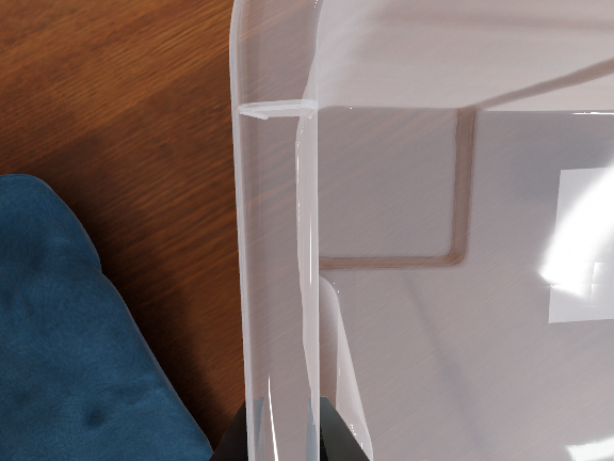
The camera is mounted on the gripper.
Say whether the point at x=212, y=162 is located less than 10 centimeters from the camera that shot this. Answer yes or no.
no
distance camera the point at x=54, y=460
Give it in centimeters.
16.6 centimeters
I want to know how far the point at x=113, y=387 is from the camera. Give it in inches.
7.1 inches
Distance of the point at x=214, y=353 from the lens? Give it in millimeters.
235 millimeters
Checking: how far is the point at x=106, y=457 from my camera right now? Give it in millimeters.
182 millimeters
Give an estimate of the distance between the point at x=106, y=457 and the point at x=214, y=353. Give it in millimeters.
72 millimeters
